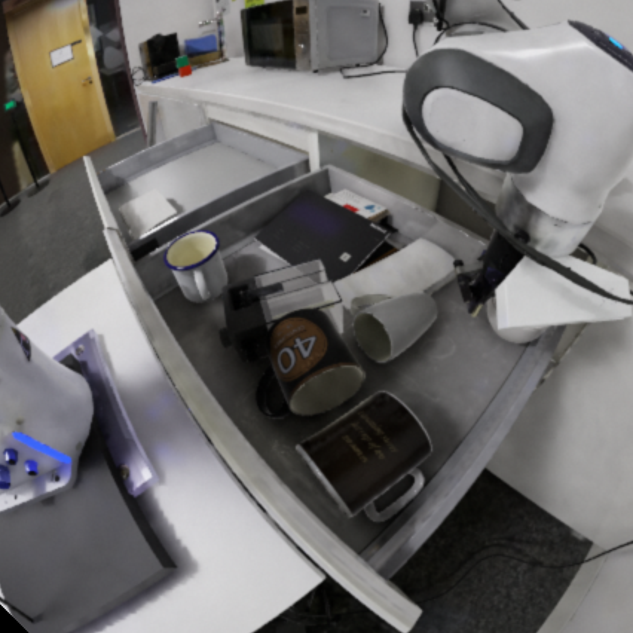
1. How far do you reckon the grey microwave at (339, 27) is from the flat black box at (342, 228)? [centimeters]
around 71.4 cm
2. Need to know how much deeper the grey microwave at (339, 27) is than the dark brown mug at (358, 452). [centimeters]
around 44.2 cm
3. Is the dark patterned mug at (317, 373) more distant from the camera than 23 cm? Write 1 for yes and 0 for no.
1
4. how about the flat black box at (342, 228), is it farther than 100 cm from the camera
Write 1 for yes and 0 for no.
0
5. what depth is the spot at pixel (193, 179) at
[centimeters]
around 81.0 cm
